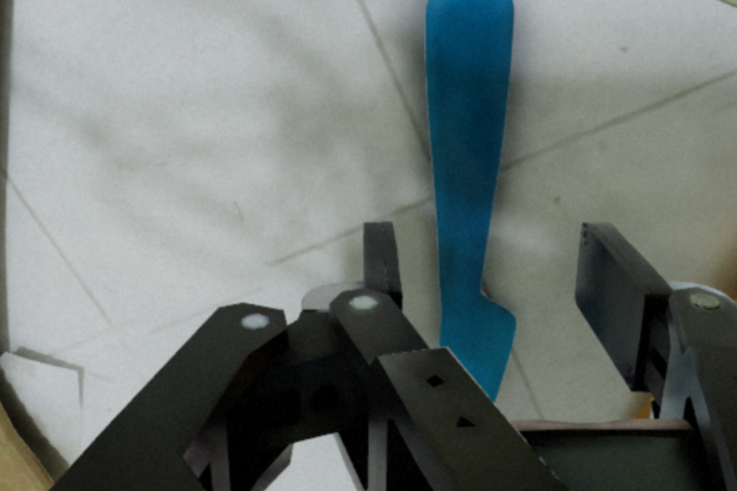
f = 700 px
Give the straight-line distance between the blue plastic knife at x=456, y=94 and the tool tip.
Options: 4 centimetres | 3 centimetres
4 centimetres

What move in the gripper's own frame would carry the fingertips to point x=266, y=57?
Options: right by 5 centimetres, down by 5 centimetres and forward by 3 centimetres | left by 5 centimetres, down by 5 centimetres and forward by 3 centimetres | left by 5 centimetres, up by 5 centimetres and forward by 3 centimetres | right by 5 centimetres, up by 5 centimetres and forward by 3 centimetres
left by 5 centimetres, up by 5 centimetres and forward by 3 centimetres

